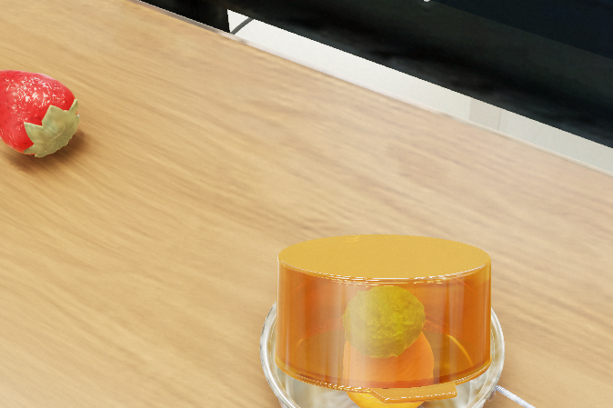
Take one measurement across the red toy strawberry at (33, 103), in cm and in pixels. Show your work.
Real size ~ 3.9 cm
Edges: (33, 72), (33, 154)
Apparent size = 154 - 72 = 82 px
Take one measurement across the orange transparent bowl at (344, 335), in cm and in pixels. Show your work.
Real size ~ 7.8 cm
Edges: (275, 318), (490, 318)
Apparent size = 490 - 275 = 215 px
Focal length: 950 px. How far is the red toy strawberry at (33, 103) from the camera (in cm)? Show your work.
Distance from the camera = focal length * real size / apparent size = 950 * 3.9 / 82 = 45.2 cm
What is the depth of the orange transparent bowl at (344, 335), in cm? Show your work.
Distance from the camera = focal length * real size / apparent size = 950 * 7.8 / 215 = 34.5 cm
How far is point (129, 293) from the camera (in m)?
0.422
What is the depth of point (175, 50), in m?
0.543
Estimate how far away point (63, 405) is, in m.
0.382
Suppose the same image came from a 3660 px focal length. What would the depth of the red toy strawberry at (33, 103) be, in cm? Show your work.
Distance from the camera = focal length * real size / apparent size = 3660 * 3.9 / 82 = 174.1 cm
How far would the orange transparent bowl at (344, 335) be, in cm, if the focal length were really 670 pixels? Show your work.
Distance from the camera = focal length * real size / apparent size = 670 * 7.8 / 215 = 24.3 cm
